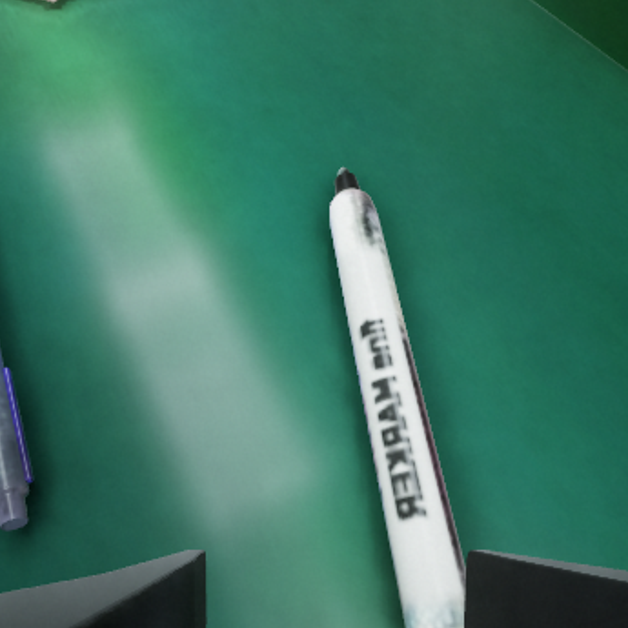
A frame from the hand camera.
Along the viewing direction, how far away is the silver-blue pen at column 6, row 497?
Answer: Approximately 0.150m.
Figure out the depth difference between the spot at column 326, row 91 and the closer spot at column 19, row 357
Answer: Approximately 0.086m.
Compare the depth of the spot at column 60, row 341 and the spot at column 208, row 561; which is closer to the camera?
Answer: The spot at column 208, row 561.
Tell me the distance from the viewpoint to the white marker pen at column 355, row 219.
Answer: Approximately 0.203m.
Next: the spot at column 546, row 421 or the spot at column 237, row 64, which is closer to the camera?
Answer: The spot at column 546, row 421.
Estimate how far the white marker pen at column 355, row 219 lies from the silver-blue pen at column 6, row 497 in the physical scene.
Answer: Approximately 0.132m.
